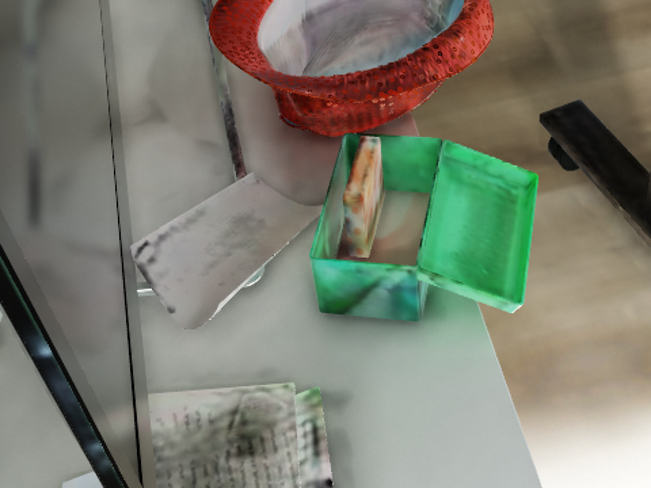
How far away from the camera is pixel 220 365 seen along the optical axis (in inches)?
34.18

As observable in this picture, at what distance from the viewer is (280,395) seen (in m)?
0.838

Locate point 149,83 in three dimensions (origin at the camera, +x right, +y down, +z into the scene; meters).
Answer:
(-0.168, -0.154, 1.107)

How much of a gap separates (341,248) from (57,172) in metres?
0.302

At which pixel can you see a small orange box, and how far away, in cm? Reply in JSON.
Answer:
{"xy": [358, 209], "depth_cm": 87.9}

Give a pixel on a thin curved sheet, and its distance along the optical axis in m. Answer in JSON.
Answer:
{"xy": [204, 282], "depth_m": 0.898}

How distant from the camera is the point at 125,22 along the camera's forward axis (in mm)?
1179

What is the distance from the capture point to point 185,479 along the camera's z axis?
798mm

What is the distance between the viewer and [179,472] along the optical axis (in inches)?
31.57

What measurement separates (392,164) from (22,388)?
1.119 feet

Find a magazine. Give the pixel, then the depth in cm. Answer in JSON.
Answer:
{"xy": [312, 471], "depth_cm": 79.2}

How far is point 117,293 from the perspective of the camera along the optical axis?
0.788 m

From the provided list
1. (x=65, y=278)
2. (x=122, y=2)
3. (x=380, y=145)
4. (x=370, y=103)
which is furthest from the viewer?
(x=122, y=2)

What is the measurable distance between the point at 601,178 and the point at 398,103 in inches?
29.50

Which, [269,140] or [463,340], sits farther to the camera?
[269,140]

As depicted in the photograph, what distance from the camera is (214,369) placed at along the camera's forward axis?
2.842 feet

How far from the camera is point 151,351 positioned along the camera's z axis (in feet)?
2.902

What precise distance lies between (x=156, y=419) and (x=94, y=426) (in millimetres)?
223

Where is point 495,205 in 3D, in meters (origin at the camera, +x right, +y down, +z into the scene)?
(0.134, -0.030, 0.908)

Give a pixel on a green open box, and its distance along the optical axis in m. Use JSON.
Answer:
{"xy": [463, 232], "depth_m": 0.880}

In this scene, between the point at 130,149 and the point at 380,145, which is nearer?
the point at 380,145
